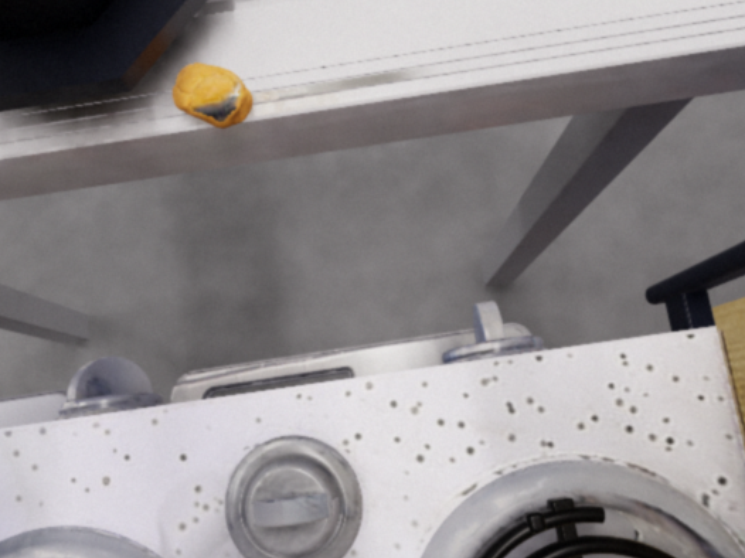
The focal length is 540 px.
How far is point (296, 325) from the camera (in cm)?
77.8
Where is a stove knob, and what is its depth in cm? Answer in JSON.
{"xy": [295, 517], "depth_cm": 20.0}
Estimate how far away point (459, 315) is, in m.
0.765
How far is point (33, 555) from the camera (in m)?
0.214
